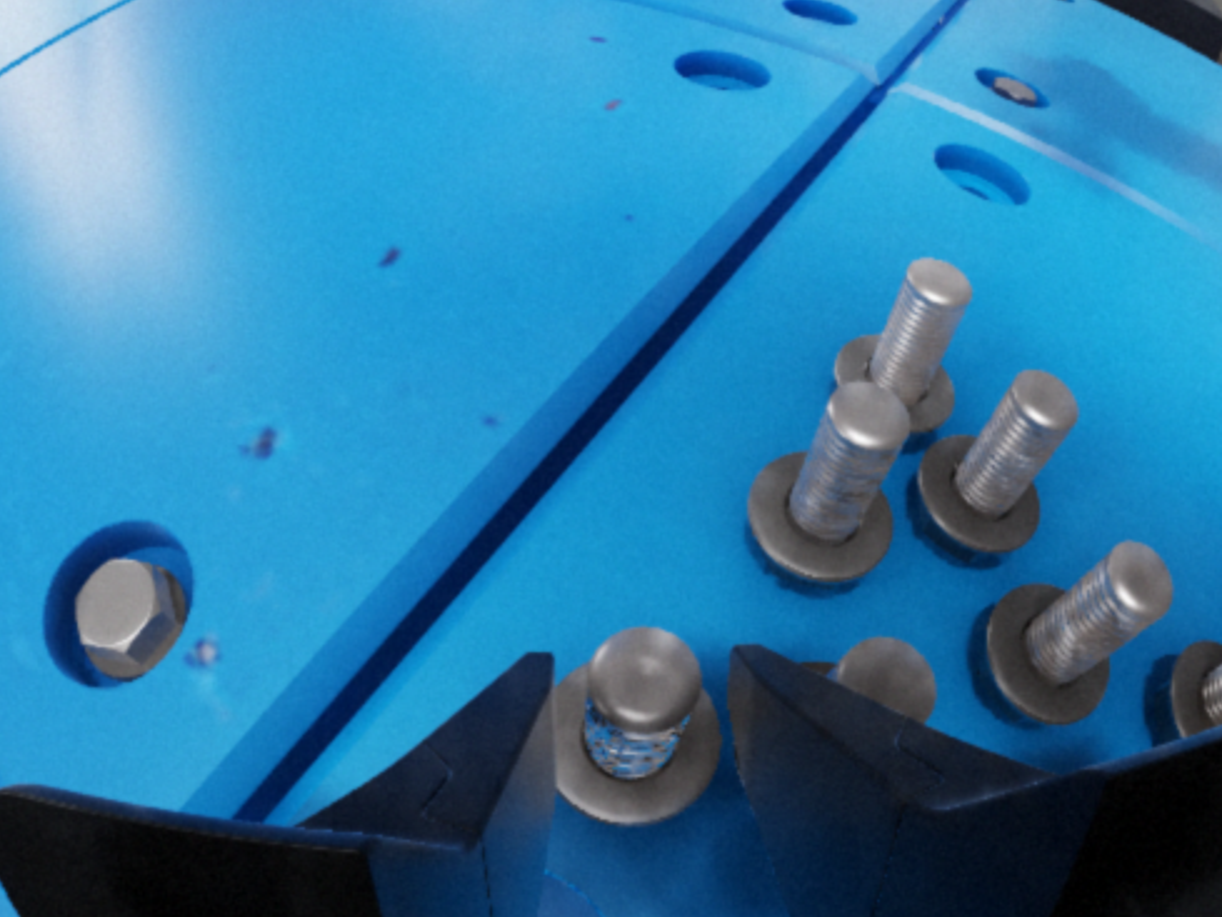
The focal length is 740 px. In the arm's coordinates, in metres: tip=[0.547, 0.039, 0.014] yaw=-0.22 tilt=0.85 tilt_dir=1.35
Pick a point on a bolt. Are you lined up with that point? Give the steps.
Bolt: at (113, 618)
Going straight down, the gripper lands at: (631, 728)
Offset right in the picture: about -0.121 m
Offset up in the picture: about 0.024 m
Picture right, in the arm's axes = (cos(yaw), sin(yaw)) = (cos(-0.22), sin(-0.22)) = (0.976, -0.218)
Picture up, in the arm's axes = (-sin(yaw), cos(yaw)) = (0.218, 0.976)
Move = offset right * picture right + offset up * picture up = -0.121 * (0.976, -0.218) + 0.024 * (0.218, 0.976) = (-0.113, 0.050) m
Target = tip + move = (0.547, 0.039) + (-0.113, 0.050) = (0.434, 0.089) m
Length of the move = sqrt((-0.113)^2 + 0.050^2) = 0.124 m
Lined up (within 0.02 m)? 0.124 >= 0.02, so no
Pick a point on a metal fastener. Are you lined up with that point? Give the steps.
Metal fastener: at (1008, 638)
Going straight down, the gripper lands at: (631, 728)
Offset right in the picture: about 0.080 m
Offset up in the picture: about 0.010 m
Picture right, in the arm's axes = (cos(yaw), sin(yaw)) = (cos(-0.22), sin(-0.22)) = (0.976, -0.218)
Picture up, in the arm's axes = (-sin(yaw), cos(yaw)) = (0.218, 0.976)
Move = offset right * picture right + offset up * picture up = 0.080 * (0.976, -0.218) + 0.010 * (0.218, 0.976) = (0.080, -0.008) m
Target = tip + move = (0.547, 0.039) + (0.080, -0.008) = (0.627, 0.031) m
Length of the move = sqrt(0.080^2 + (-0.008)^2) = 0.080 m
Lined up (within 0.02 m)? 0.080 >= 0.02, so no
